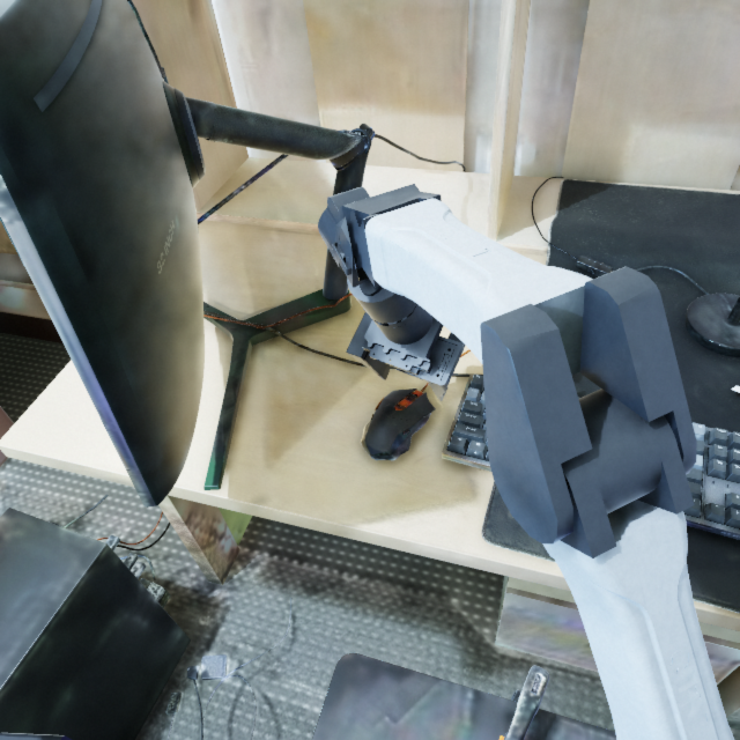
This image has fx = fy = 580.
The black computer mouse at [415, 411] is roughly 2.3 inches across.
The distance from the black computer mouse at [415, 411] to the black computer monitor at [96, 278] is 17.6 inches.
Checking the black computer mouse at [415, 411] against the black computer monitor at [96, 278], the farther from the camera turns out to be the black computer mouse.
